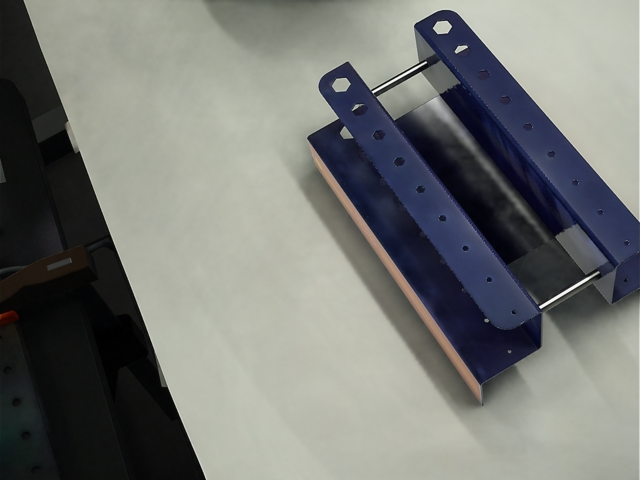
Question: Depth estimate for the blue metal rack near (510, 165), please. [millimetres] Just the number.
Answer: 590

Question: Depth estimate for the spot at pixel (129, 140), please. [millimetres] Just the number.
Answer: 689

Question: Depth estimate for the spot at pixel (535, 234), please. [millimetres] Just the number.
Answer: 625

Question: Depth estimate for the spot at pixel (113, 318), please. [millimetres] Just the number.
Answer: 801

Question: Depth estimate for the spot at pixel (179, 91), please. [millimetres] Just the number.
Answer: 711

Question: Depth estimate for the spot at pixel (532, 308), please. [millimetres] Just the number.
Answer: 517

